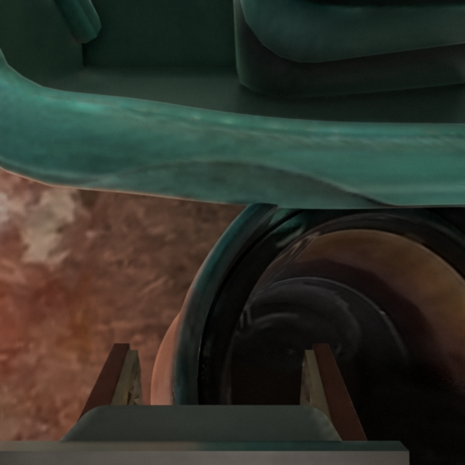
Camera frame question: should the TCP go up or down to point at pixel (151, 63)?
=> Up.
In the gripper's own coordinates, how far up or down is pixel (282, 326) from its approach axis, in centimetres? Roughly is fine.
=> Down by 2cm.
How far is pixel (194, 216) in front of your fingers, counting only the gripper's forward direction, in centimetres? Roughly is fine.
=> Approx. 10cm.
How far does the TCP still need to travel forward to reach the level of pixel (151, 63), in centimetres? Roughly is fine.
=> Approx. 13cm.
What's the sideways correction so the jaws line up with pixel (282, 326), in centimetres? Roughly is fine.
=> Right by 2cm.
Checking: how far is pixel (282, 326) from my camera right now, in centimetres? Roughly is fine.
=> Approx. 19cm.
